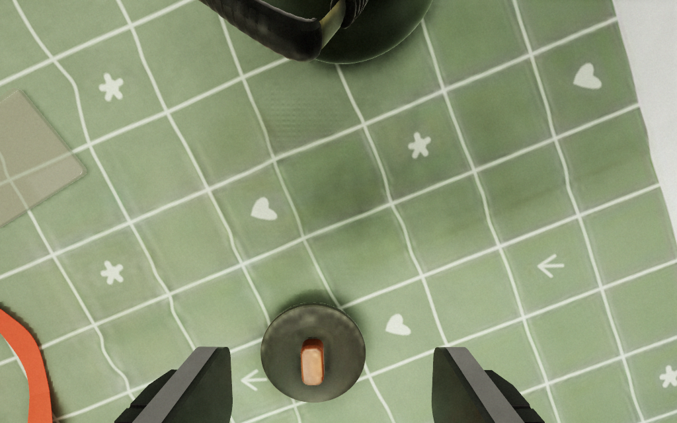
**What depth would a depth sensor at the camera report for the orange lanyard near x=41, y=401? Tell me briefly.**
170 millimeters, roughly.

**The dark pot lid near x=312, y=362 and the orange lanyard near x=41, y=401: distance? Answer in a sentence.**
My estimate is 171 millimeters.

**Work out how far the dark pot lid near x=312, y=362 is from the camera's viewpoint. Tell me briefly.**
147 millimeters.

